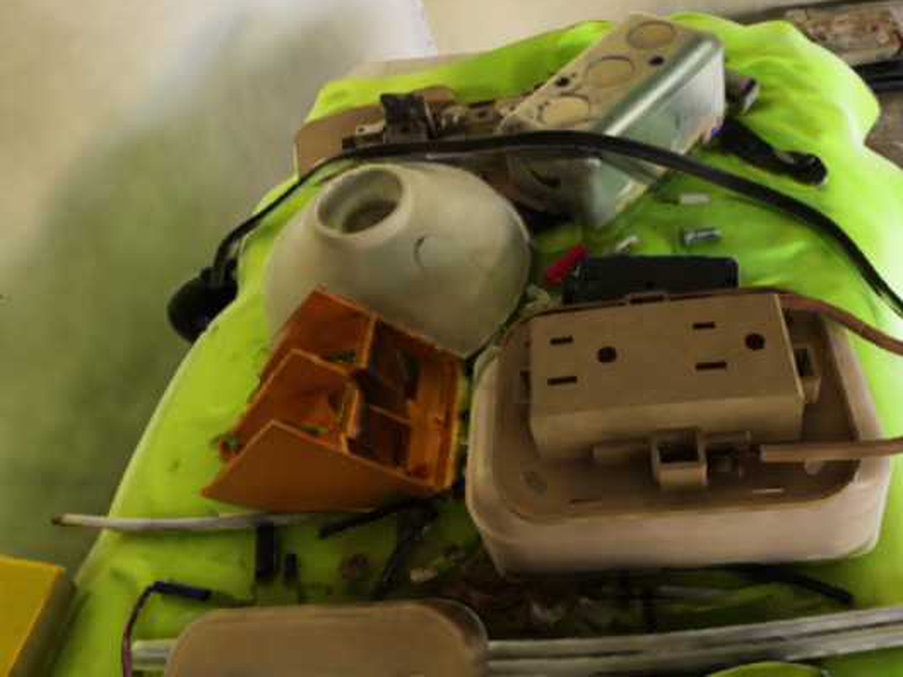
how far away is the orange compartmented plastic box at pixel (385, 426) from the beige electrical socket at pixel (614, 438)
Answer in centimetres. Answer: About 10.1 cm.
What would you say the width of the orange compartmented plastic box at pixel (385, 426) is (centimetres)? Answer: About 7.5 cm.
Would you say the black cord at pixel (190, 300) or the orange compartmented plastic box at pixel (385, 426) is farther from the camera? Answer: The black cord.
Please tell me the depth of the beige electrical socket at pixel (614, 438) as seen from the camera. Answer in centimetres. Answer: About 20.0 cm.
